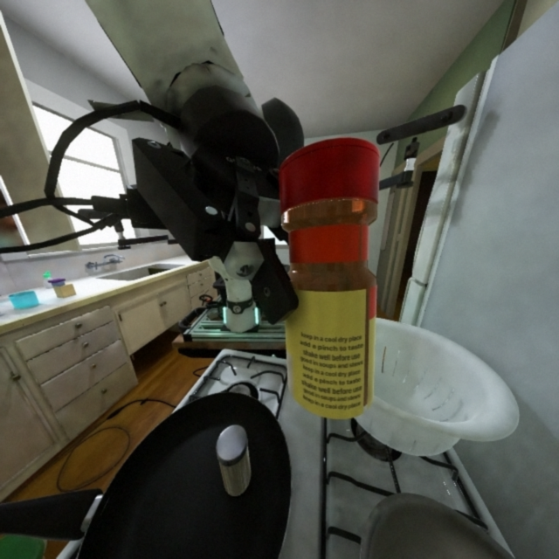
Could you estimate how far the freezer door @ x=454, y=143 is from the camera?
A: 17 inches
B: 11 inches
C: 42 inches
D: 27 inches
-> A
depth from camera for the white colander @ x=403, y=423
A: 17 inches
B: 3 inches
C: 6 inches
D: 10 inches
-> D
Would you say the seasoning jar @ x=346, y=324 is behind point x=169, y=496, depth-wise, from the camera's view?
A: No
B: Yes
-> A
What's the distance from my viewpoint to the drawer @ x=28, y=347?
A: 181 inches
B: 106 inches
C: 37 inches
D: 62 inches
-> C
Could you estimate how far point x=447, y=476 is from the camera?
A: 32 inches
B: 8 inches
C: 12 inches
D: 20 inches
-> C
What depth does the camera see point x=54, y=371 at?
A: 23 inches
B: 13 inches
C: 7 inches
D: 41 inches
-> D
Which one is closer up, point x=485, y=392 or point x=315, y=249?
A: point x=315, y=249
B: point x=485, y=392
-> A
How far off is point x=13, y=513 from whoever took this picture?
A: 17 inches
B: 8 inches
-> B
